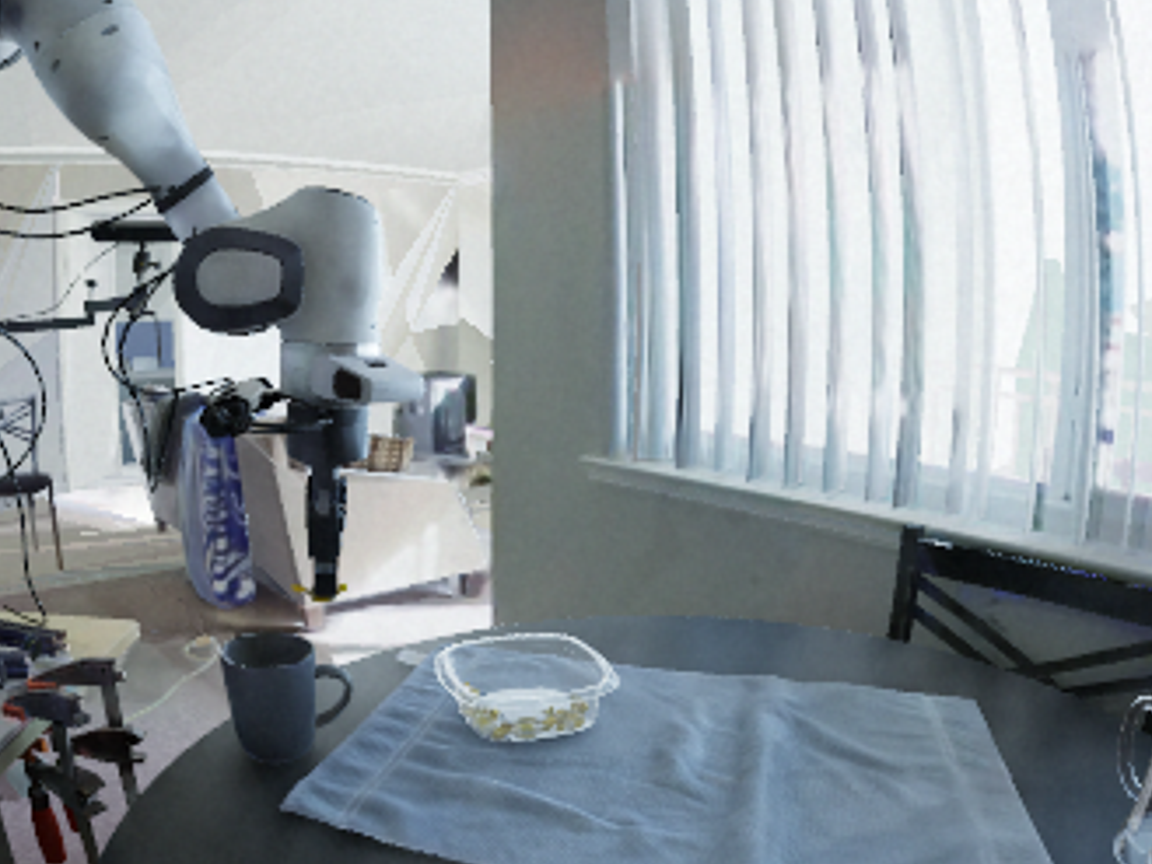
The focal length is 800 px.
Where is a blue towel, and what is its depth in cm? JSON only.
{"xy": [863, 848], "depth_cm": 54.7}
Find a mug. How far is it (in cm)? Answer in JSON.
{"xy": [288, 673], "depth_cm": 68.7}
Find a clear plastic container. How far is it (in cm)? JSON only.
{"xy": [540, 673], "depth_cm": 89.0}
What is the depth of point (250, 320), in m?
0.625
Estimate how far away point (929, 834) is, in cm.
54.5
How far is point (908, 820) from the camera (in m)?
0.573
